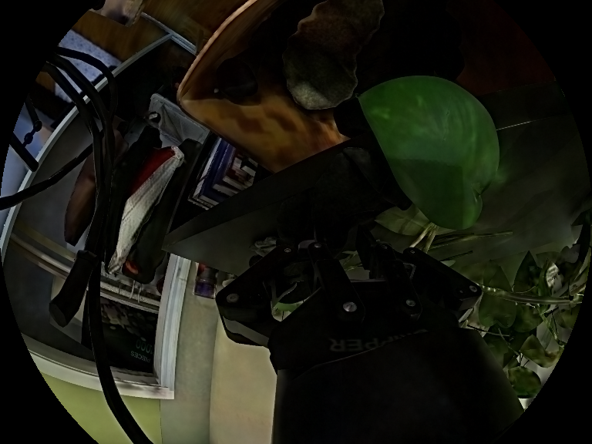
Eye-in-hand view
which is nearer, the green trailing plant located at [443, 151] or the point at [499, 243]
(A) the point at [499, 243]
(B) the green trailing plant located at [443, 151]

B

which is nearer, the point at [394, 291] or the point at [132, 98]
(A) the point at [132, 98]
(B) the point at [394, 291]

B

which is nearer, the point at [465, 155] or the point at [118, 82]
(A) the point at [465, 155]
(B) the point at [118, 82]

A

which is nearer, the point at [463, 217] or the point at [376, 196]
(A) the point at [376, 196]
(B) the point at [463, 217]

B

distance from the point at [463, 217] to the green trailing plant located at [443, 151]?
(A) 3.7 cm
(B) 2.5 cm
(C) 5.4 cm

A

